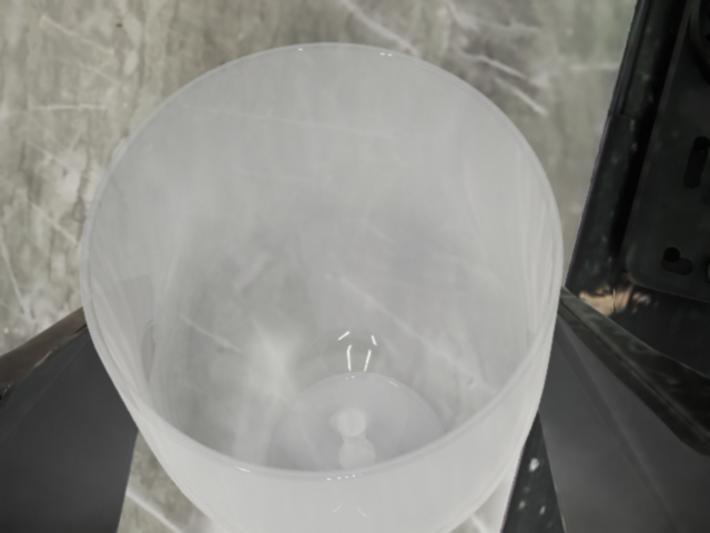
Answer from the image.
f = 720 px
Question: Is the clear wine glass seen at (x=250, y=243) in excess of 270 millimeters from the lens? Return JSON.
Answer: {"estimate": false}

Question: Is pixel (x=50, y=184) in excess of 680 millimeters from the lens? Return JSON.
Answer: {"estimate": false}

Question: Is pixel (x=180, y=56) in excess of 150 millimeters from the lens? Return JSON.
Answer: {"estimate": true}

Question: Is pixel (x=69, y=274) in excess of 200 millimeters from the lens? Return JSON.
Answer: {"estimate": true}

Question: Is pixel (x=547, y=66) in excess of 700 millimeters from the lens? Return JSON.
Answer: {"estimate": false}

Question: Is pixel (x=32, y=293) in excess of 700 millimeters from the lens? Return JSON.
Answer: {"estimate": false}

